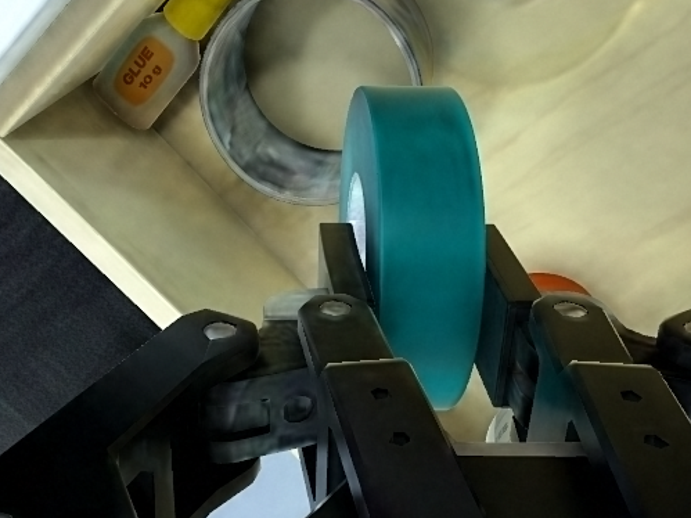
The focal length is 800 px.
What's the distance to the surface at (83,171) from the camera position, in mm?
The camera is 295 millimeters from the surface at (83,171).
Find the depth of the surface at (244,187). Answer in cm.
Close to 35.5 centimeters.
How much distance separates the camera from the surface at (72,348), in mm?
1385 millimeters, roughly.
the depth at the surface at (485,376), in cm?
Maybe 15.2 centimeters.
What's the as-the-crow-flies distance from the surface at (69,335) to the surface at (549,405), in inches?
Best guess: 53.5 inches.
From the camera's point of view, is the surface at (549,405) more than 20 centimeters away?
nope
